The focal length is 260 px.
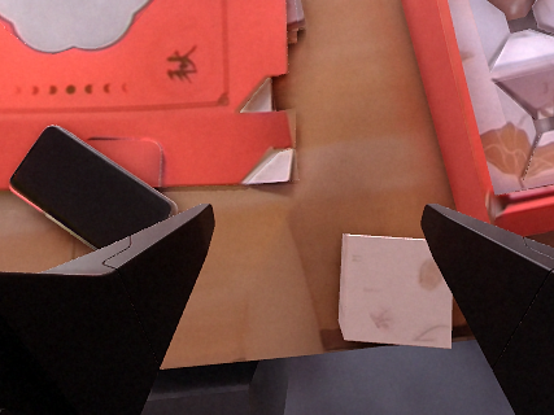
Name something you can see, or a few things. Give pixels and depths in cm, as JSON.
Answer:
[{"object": "small white box", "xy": [406, 271], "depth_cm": 20.2}, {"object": "black phone", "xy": [94, 182], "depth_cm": 27.5}]

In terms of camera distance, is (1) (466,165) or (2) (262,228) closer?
(1) (466,165)

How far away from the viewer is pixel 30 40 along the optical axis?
30.0cm

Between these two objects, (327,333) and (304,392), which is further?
(304,392)

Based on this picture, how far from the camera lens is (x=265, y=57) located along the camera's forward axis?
263mm

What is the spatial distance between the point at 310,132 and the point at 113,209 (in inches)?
8.15

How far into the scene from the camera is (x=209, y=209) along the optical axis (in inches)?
4.22

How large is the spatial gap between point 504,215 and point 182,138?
0.290 meters

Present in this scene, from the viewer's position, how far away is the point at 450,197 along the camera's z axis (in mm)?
243

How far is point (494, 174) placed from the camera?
20.5 cm

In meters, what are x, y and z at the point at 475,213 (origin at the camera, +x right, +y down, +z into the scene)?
(0.164, 0.005, 0.204)

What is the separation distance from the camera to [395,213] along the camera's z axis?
24.9cm

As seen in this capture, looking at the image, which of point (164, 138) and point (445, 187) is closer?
point (445, 187)

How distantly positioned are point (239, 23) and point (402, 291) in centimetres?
28.7

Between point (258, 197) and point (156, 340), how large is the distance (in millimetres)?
196

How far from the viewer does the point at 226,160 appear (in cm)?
27.0

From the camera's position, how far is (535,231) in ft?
0.595

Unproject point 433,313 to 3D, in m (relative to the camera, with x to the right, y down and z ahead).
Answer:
(0.123, 0.082, 0.197)
